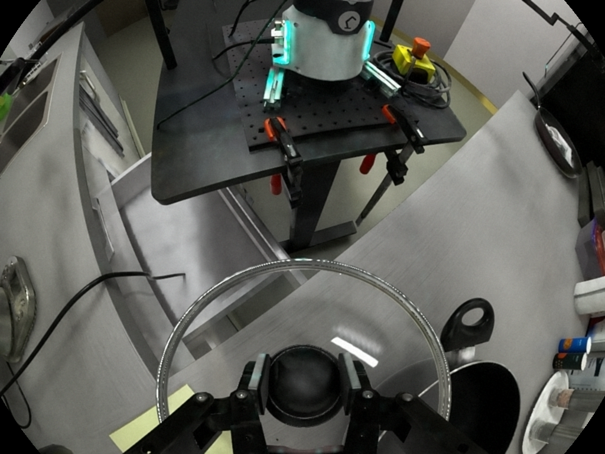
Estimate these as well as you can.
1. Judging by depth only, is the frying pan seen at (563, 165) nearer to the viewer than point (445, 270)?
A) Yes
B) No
B
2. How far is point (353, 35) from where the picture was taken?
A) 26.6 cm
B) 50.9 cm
A
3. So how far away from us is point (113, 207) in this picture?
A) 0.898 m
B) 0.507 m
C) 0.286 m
B
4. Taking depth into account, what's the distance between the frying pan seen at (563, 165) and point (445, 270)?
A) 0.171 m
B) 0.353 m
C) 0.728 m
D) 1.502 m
C
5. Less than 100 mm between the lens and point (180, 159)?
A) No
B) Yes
A
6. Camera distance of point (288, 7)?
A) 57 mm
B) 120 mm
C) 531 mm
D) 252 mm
C
